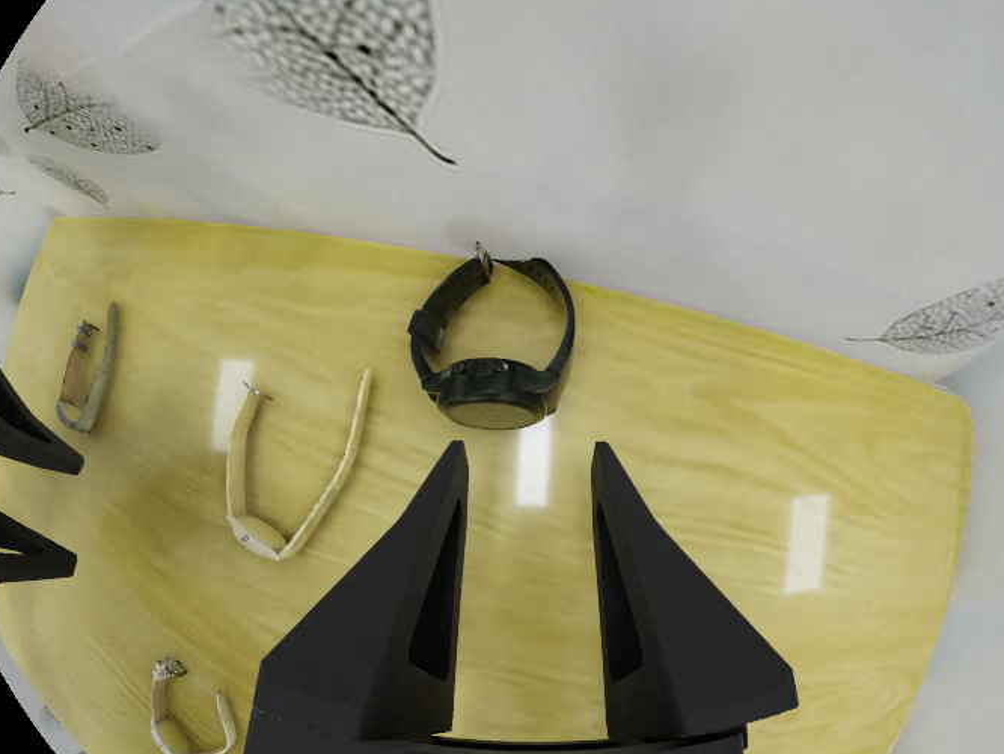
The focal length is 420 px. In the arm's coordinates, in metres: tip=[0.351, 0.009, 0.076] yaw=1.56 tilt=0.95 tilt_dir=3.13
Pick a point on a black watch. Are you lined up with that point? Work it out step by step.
Black watch: at (483, 395)
Where the gripper would land if lowered straight down: (532, 457)
Offset right in the picture ~ -0.018 m
Offset up in the picture ~ 0.023 m
Picture right, in the arm's axes = (cos(yaw), sin(yaw)) = (cos(1.56), sin(1.56)) = (0.011, 1.000)
Picture up, in the arm's axes = (-sin(yaw), cos(yaw)) = (-1.000, 0.011)
Move = offset right * picture right + offset up * picture up = -0.018 * (0.011, 1.000) + 0.023 * (-1.000, 0.011) = (-0.023, -0.018) m
Target = tip + move = (0.351, 0.009) + (-0.023, -0.018) = (0.328, -0.009) m
Distance to move = sqrt((-0.023)**2 + (-0.018)**2) = 0.029 m
Lined up (within 0.02 m)? 0.029 >= 0.02, so no
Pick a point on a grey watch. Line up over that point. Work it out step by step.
Grey watch: at (76, 418)
Where the gripper would land if lowered straight down: (532, 457)
Offset right in the picture ~ -0.356 m
Offset up in the picture ~ 0.002 m
Picture right, in the arm's axes = (cos(yaw), sin(yaw)) = (cos(1.56), sin(1.56)) = (0.011, 1.000)
Picture up, in the arm's axes = (-sin(yaw), cos(yaw)) = (-1.000, 0.011)
Move = offset right * picture right + offset up * picture up = -0.356 * (0.011, 1.000) + 0.002 * (-1.000, 0.011) = (-0.006, -0.356) m
Target = tip + move = (0.351, 0.009) + (-0.006, -0.356) = (0.345, -0.347) m
Distance to move = sqrt((-0.006)**2 + (-0.356)**2) = 0.356 m
Lined up before moving (within 0.02 m)? 0.356 >= 0.02, so no
